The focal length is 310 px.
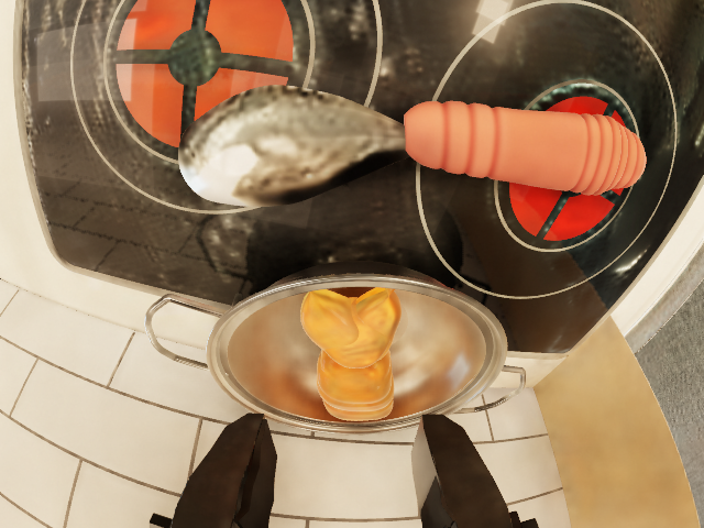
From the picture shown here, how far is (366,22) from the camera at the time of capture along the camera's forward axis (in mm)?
56

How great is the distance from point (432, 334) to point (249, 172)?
8.9cm

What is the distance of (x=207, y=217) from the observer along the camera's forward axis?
89mm

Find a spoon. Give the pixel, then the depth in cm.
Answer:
(598, 154), 5.7 cm

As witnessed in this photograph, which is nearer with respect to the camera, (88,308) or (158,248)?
(158,248)

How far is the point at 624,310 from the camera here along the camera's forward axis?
0.13 m

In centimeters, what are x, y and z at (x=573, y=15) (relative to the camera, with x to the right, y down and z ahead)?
(5.7, -6.4, 4.8)

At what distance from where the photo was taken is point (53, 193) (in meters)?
0.08

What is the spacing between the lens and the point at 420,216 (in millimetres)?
89

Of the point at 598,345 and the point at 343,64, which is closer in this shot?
the point at 343,64

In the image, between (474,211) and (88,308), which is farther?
(88,308)

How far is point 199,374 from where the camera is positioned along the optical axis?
0.13 m

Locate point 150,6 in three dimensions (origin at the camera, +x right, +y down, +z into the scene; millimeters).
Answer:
(-50, -64, 47)

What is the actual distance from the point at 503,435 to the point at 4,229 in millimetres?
297

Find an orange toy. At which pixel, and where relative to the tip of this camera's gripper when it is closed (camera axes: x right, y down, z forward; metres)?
(348,389), offset (0.001, -0.011, 0.013)

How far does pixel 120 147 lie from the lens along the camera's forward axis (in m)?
0.07

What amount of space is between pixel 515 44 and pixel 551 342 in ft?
0.45

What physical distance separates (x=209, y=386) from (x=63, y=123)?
0.408ft

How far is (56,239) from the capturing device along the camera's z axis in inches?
3.59
